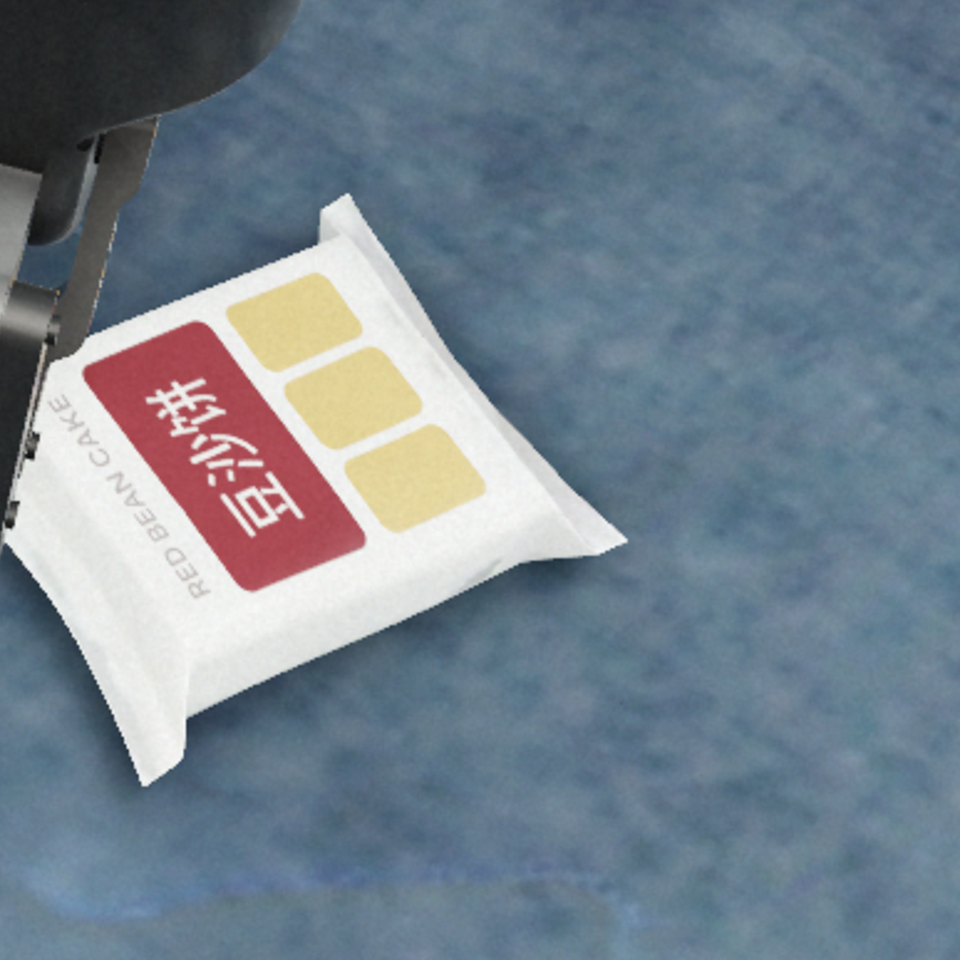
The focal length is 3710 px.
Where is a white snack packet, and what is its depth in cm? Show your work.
Location: (355, 430)
Opposite edges: (54, 606), (469, 377)
Size in the image = √((469 - 54)² + (606 - 377)²) = 474 px
Actual size ≈ 9.4 cm
Depth = focal length × actual size / size in the image = 3710 × 9.4 / 474 = 73.6 cm
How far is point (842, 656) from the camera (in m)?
0.736
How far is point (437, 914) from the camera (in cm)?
70.0
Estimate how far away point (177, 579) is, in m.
0.698
